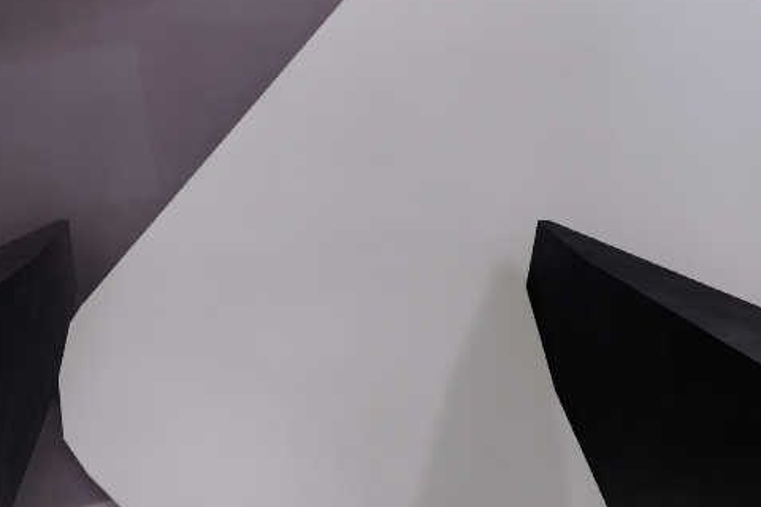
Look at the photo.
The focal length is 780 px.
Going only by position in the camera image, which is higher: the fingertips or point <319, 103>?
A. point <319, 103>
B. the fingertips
A
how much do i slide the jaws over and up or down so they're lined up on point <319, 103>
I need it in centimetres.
right by 0.3 cm / up by 1.6 cm
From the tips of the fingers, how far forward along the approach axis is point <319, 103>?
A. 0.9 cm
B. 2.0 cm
B
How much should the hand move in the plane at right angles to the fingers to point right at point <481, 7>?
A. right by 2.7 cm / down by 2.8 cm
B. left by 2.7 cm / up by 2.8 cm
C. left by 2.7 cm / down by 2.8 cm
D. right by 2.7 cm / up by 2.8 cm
D
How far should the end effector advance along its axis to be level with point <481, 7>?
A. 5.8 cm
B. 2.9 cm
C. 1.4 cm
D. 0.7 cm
B
